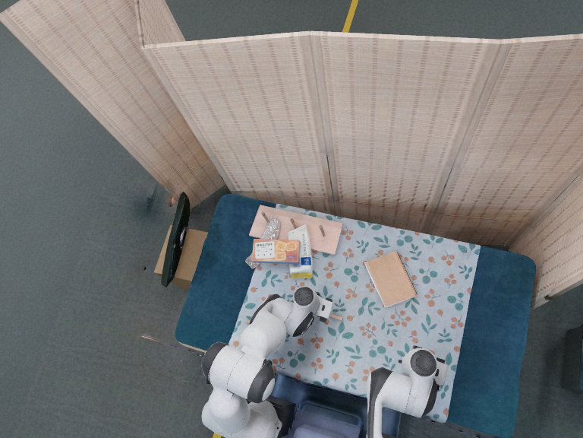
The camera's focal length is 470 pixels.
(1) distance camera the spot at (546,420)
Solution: Roughly 7.8 ft
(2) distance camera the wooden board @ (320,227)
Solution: Roughly 6.5 ft
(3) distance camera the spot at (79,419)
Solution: Roughly 8.9 ft
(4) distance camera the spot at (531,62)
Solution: Roughly 4.1 ft
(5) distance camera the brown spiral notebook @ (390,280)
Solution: Roughly 6.5 ft
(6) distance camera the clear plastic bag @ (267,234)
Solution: Roughly 6.9 ft
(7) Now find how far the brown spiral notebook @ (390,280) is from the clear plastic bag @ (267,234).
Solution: Roughly 1.9 ft
